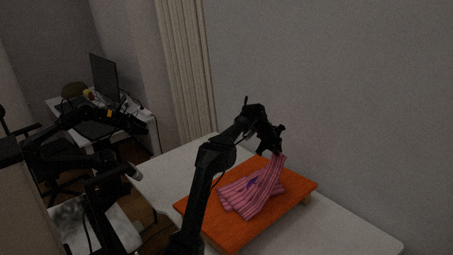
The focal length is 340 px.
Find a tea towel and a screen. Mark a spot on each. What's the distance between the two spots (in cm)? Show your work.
Tea towel: pixel (247, 195), depth ~ 136.8 cm
Screen: pixel (108, 68), depth ~ 266.6 cm
Difference in the image plane ~ 125.2 cm
Depth difference = 266.6 - 136.8 = 129.8 cm
Distance = sqrt(difference in the image plane**2 + depth difference**2) = sqrt(125.2**2 + 129.8**2) = 180.3 cm
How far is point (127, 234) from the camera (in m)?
1.830
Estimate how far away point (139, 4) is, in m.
2.533
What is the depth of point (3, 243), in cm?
84.8
